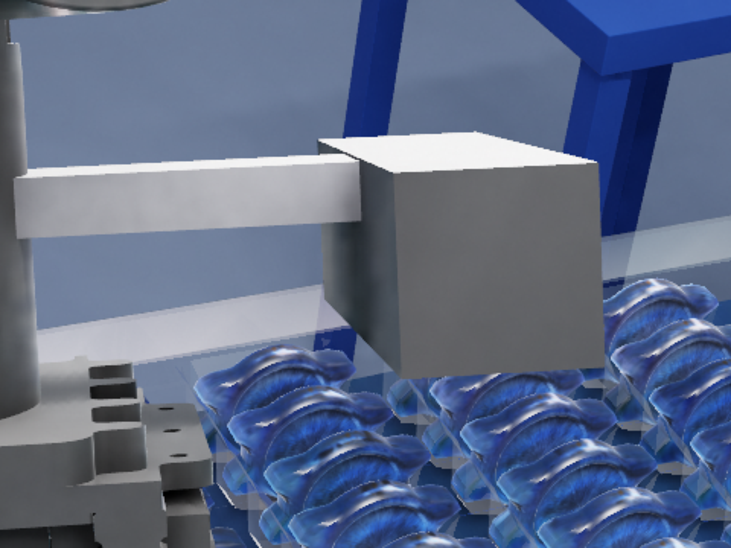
(1) How far from the camera would you say the spot at pixel x=594, y=239 is? A rough figure will do.
Solution: ~30 cm
(2) depth from camera for the spot at pixel x=0, y=149
A rough figure will do.
Solution: ~32 cm
(3) Straight-line distance, the spot at pixel x=594, y=239 to the spot at pixel x=434, y=186? A rough figure will do.
Solution: ~2 cm
(4) Depth to the spot at pixel x=186, y=483, please. A rough figure will do.
Solution: ~31 cm
(5) I need to know: is the spot at pixel x=133, y=481 over 10 cm from the camera? True or false?
Solution: true
(6) Looking at this photo, what's the depth of the spot at pixel x=434, y=186? A rough figure will do.
Solution: ~29 cm
(7) I'd like the distance from the camera to the spot at pixel x=535, y=258. A rough figure will do.
Solution: ~30 cm
